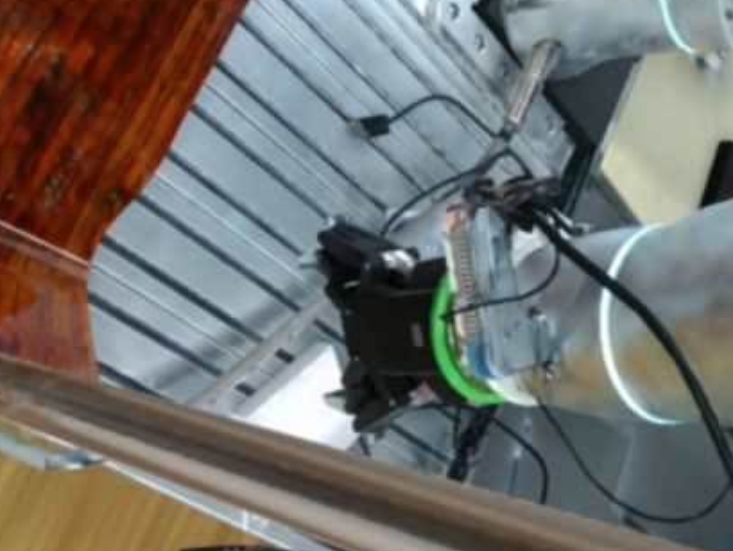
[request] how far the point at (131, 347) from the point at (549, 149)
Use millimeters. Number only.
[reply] 519
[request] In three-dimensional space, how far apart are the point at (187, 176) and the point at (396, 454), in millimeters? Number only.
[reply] 351
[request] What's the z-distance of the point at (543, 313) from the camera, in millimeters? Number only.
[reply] 544
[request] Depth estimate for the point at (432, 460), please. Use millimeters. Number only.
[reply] 1041
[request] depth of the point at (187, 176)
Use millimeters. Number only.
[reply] 808
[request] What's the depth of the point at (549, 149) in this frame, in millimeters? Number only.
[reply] 1117
